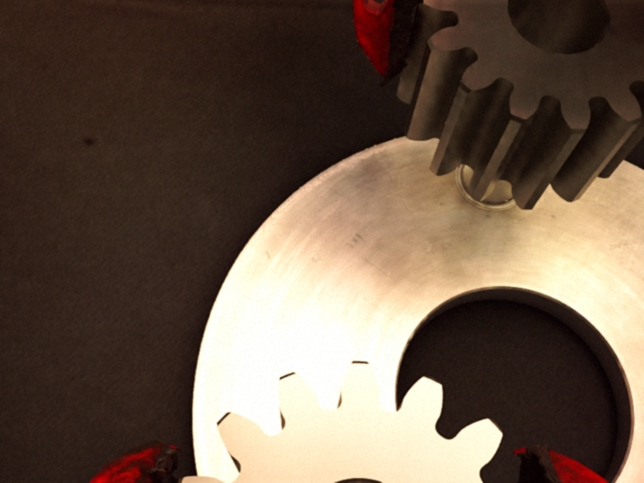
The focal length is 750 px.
sensor-to-spot at (x=373, y=279) distance (millimeters): 171
farther from viewpoint the spot at (x=204, y=345) vs the spot at (x=610, y=142): spot at (x=204, y=345)
farthest of the spot at (x=98, y=23) and the spot at (x=434, y=333): spot at (x=98, y=23)
measured distance the spot at (x=98, y=23) to the spot at (x=434, y=333) (millimeters): 125
the spot at (x=378, y=262) depth (millimeters): 173
the spot at (x=432, y=259) z distance from camera (millimeters): 173
